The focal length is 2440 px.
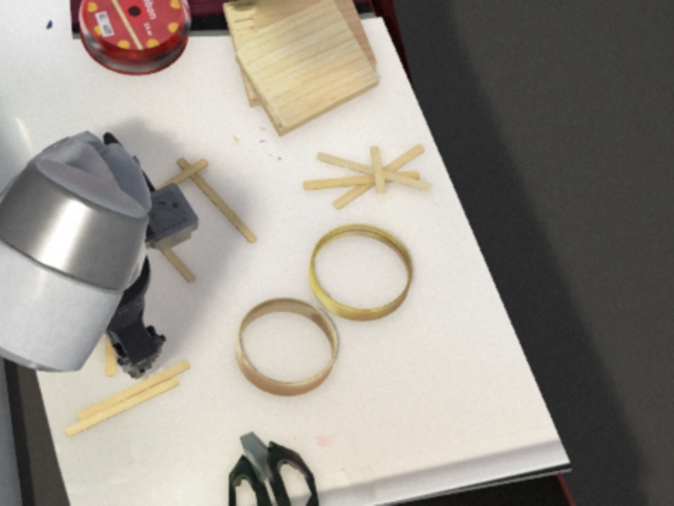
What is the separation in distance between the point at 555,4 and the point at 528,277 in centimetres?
44.1

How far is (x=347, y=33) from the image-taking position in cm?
238.4

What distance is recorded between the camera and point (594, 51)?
331.1 centimetres

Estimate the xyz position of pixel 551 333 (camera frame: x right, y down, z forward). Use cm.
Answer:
(27.0, 10.2, 307.3)

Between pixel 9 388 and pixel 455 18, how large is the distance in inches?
32.35

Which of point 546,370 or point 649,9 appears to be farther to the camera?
point 649,9

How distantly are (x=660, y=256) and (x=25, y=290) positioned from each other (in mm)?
1802

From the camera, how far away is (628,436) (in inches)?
118.49

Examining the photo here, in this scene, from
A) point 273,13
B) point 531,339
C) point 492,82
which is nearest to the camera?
point 273,13

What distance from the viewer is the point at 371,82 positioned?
2.356 m

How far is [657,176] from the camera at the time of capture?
3.216m

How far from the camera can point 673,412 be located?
303.4cm

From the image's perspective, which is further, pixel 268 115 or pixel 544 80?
pixel 544 80

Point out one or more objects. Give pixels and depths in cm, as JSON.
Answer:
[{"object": "wooden panel", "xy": [305, 58], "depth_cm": 236.2}, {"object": "black scissors", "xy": [263, 456], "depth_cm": 215.3}, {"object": "beige tape roll", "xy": [256, 380], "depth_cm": 218.1}, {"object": "popsicle stick", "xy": [106, 404], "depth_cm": 216.3}, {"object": "yellow tape roll", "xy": [381, 236], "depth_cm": 227.8}]

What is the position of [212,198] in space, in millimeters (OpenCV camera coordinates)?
(-116, -51, 2286)

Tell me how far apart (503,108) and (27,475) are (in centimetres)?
82.3

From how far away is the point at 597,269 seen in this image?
313.1 centimetres

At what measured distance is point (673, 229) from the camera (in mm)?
3175
